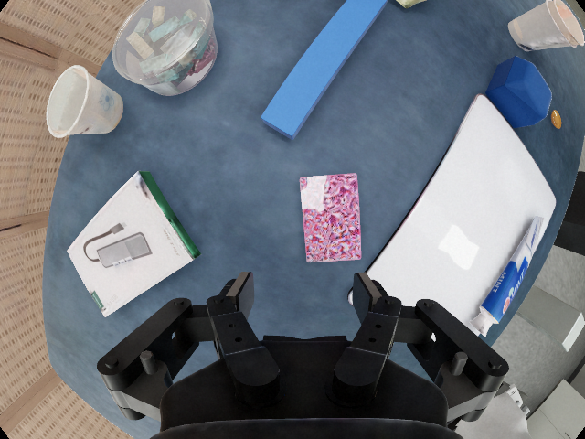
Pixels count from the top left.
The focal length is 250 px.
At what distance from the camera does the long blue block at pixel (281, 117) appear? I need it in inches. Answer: 8.0 in
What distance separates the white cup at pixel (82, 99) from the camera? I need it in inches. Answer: 7.5 in
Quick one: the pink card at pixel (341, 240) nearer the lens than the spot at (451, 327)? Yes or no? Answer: no
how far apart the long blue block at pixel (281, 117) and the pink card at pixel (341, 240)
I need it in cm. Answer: 12.9 cm
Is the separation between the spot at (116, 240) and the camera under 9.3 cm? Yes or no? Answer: no
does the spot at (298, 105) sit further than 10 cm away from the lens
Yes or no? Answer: yes
